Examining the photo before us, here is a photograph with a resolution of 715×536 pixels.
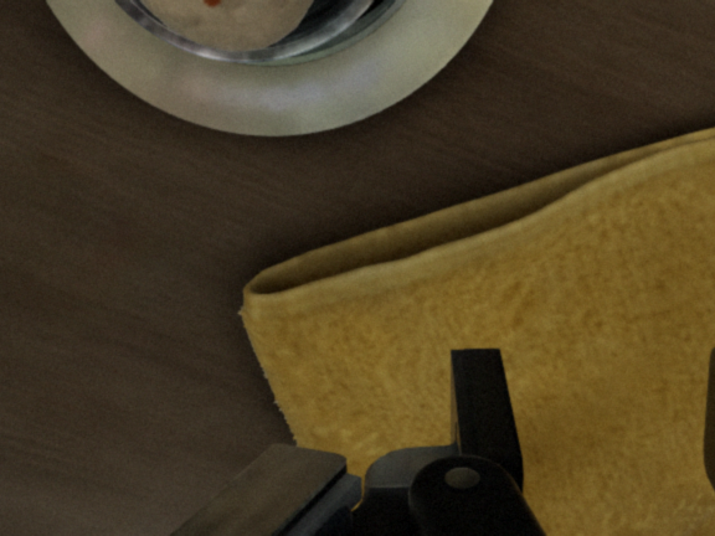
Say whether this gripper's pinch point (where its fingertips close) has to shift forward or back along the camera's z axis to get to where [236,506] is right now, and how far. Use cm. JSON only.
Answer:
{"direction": "back", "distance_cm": 5.8}

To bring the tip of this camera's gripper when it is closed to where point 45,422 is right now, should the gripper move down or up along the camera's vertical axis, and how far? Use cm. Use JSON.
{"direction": "down", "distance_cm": 2.4}

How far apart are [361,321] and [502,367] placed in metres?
0.124

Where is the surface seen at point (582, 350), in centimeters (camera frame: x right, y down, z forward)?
(5.9, 2.2, 28.4)

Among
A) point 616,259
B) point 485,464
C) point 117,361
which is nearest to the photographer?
point 485,464

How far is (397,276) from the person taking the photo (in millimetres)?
279

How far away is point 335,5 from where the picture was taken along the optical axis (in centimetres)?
22.5

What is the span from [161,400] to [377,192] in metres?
0.088

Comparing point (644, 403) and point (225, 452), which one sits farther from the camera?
point (225, 452)

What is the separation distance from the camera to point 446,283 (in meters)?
0.278

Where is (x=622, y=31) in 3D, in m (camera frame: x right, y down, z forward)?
(0.067, -0.059, 0.273)

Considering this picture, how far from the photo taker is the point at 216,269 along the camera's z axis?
30.1cm

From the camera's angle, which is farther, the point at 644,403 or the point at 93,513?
the point at 93,513

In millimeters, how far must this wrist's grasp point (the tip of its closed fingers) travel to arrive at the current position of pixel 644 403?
118

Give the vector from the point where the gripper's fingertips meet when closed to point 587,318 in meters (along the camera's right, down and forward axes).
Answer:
(0.022, -0.008, 0.114)

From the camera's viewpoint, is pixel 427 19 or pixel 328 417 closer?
pixel 427 19

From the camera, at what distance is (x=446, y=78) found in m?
0.279

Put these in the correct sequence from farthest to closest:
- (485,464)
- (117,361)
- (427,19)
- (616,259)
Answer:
(117,361) > (616,259) > (427,19) > (485,464)

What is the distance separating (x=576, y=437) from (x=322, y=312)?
75 millimetres

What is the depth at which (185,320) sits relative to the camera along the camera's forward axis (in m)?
0.307

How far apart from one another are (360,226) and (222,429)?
0.244ft

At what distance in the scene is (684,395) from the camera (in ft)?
0.910

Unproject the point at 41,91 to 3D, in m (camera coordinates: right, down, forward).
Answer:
(-0.081, -0.046, 0.285)

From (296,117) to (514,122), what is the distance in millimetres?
60

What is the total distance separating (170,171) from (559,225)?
103 mm

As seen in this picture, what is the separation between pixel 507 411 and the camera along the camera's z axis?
0.473ft

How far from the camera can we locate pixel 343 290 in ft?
0.919
